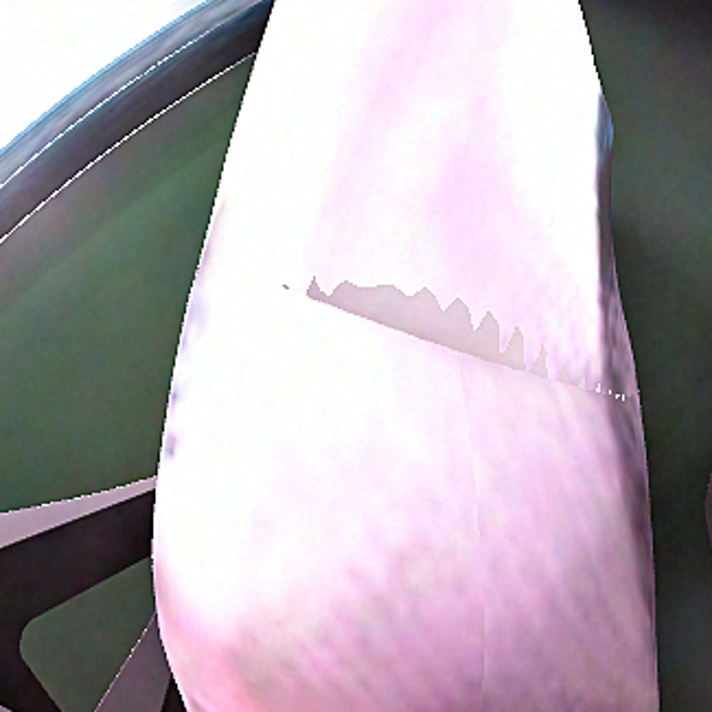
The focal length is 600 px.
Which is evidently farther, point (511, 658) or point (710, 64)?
point (710, 64)

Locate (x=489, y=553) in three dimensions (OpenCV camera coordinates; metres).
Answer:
(0.017, 0.026, 0.074)

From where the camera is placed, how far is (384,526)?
0.238 feet

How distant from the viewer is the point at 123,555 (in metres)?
0.080

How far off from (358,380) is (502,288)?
1.09 inches

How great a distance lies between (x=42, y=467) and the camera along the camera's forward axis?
154mm

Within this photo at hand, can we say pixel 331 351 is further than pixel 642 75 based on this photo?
No

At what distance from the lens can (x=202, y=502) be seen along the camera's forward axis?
7.4cm

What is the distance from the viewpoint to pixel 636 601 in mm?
83

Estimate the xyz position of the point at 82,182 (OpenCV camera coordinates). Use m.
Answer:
(-0.093, -0.054, 0.180)

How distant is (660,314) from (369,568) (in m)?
0.093

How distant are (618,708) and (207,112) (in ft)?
0.605

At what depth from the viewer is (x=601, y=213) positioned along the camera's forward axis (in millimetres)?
100

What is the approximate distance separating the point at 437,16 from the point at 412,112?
13mm

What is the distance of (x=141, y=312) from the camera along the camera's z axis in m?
0.158

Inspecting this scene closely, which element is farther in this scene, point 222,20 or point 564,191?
point 222,20

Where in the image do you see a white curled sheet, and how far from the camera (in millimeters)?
[434, 450], 79 millimeters

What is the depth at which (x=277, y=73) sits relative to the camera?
7.4 cm
